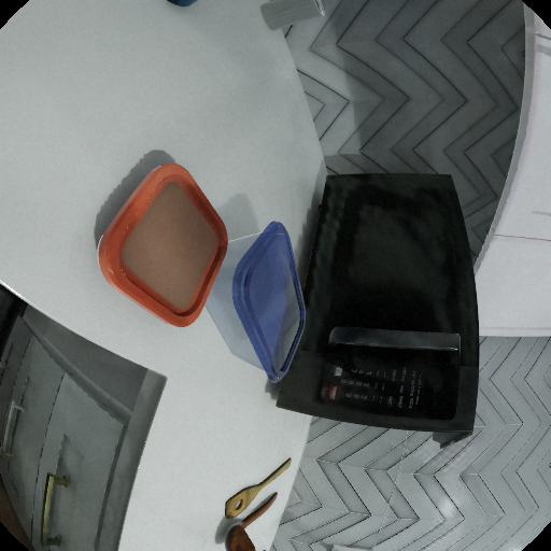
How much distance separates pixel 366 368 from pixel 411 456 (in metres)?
0.490

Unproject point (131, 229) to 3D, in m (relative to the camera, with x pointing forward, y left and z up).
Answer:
(0.135, 0.086, 0.028)

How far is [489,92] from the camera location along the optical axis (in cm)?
32.4

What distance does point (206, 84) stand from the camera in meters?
0.217

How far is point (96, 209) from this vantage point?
138 millimetres

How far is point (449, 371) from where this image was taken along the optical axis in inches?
11.40

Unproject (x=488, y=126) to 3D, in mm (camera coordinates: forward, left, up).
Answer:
(395, -526, 369)

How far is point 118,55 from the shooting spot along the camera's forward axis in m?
0.119

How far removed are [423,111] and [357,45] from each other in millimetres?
219

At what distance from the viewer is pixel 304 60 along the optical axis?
43.4 cm

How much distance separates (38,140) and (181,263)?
5.30 inches

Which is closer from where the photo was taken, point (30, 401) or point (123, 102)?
point (123, 102)

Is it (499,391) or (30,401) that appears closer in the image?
(30,401)

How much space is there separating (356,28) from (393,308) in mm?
569

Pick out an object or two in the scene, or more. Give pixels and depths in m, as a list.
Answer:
- kitchen cabinetry (41, 378): 0.300 m
- light wooden spatula (245, 494): 0.318 m
- orange-rimmed container (150, 231): 0.148 m
- dark wooden ladle (238, 539): 0.236 m
- black microwave (358, 283): 0.415 m

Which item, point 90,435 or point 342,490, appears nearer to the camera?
point 90,435

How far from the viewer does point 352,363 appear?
353 millimetres

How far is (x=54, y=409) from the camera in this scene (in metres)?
0.249
